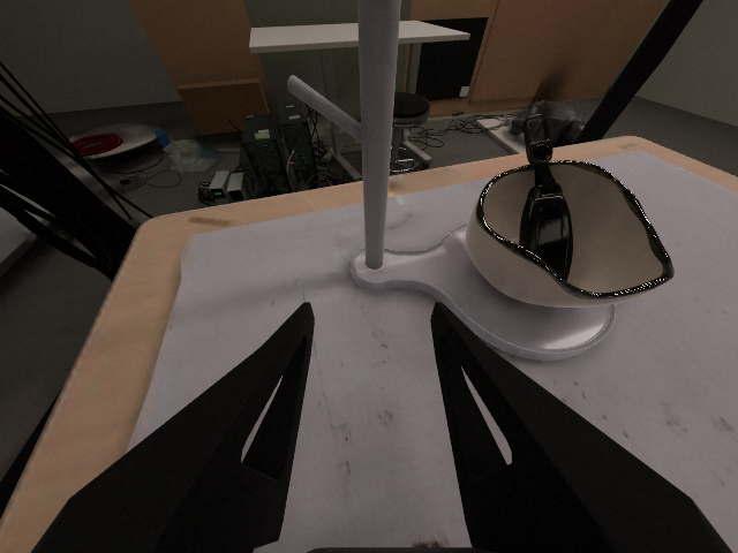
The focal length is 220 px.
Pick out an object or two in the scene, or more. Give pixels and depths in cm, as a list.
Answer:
- dark car key fob (548, 222): 18.9 cm
- computer (269, 176): 123.6 cm
- stool (413, 106): 118.5 cm

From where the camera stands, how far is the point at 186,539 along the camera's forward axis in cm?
3.7

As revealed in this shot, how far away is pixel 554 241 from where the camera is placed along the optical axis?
0.190 meters

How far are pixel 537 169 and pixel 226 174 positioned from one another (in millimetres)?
1781

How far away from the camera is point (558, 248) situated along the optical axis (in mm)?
191

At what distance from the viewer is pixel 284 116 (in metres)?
1.250

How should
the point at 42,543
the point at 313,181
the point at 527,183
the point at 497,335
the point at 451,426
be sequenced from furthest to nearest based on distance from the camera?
the point at 313,181 → the point at 527,183 → the point at 497,335 → the point at 451,426 → the point at 42,543

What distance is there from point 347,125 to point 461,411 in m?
0.160

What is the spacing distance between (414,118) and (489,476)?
1.454 m

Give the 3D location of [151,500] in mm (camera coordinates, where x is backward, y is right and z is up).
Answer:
(-36, -35, -36)

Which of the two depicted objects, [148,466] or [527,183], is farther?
[527,183]

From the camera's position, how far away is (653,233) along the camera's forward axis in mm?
171

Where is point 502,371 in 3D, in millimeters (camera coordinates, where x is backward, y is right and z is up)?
(-61, 37, -27)

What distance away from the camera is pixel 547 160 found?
0.630 ft

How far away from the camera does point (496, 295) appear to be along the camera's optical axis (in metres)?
0.216

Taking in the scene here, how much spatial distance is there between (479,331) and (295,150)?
1456mm

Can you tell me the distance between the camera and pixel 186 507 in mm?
37
